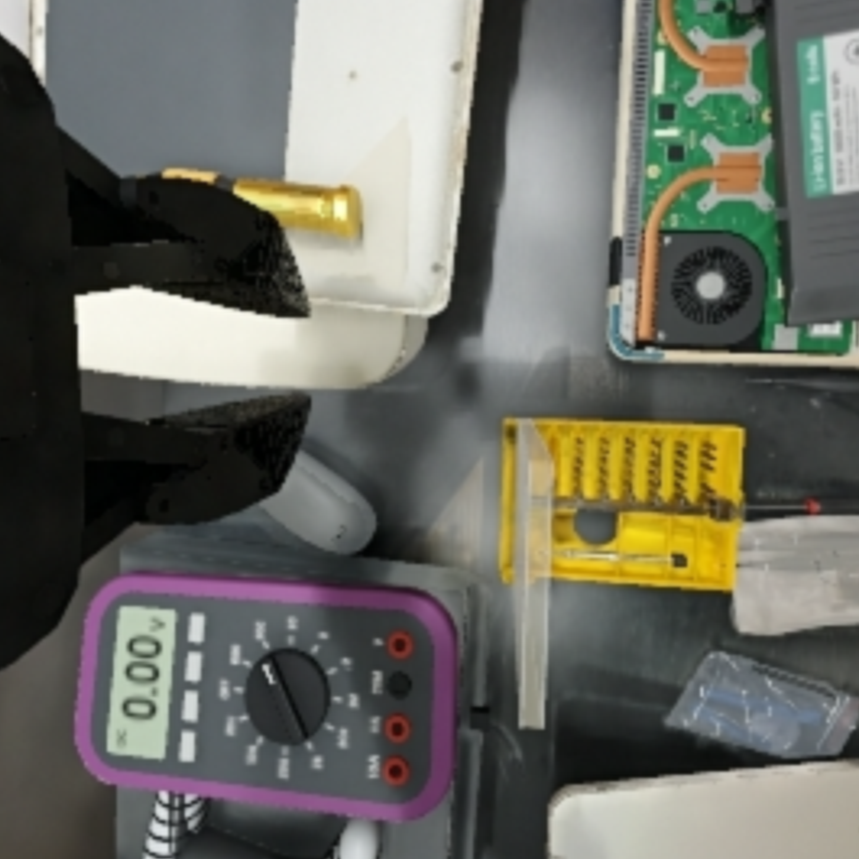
Query: how much do i slide the jaws over and up or down so they're lined up on the dark grey laptop battery located at (821, 157)
(in centimetres) Reply in plain English.
Result: It needs 26.2 centimetres to the right and 11.6 centimetres up.
Query: What tool-frame translation puts the tip on the yellow bit case located at (572, 468)? (in centimetres) Reply in plain English.
Result: Roughly 12.6 centimetres to the right, 7.7 centimetres down and 14.5 centimetres forward.
Query: Say the move that gets the fingers lined up with the open laptop located at (705, 270). (in centimetres) Reply in plain English.
Result: Roughly 20.5 centimetres to the right and 5.5 centimetres up.
Query: Where is the surface at (432, 526) left-right relative to the gripper fingers, and how far? (in centimetres) Reply in plain English.
Result: My estimate is 2.5 centimetres to the right.
Query: How much should the hand move in the plane at right angles to the fingers to point right at the surface at (653, 452)? (in centimetres) Reply in plain English.
Result: 17.9 centimetres to the right and 6.3 centimetres down in the end effector's frame.
Query: Suppose you drive the end effector forward by 20 centimetres. Would you still come up short of the open laptop located at (705, 270)?
Result: no
Query: How far does the hand have to reach forward to get level with the dark grey laptop battery located at (821, 157)? (in centimetres) Reply in plain English.
Result: The dark grey laptop battery located at (821, 157) is 12.2 centimetres ahead.
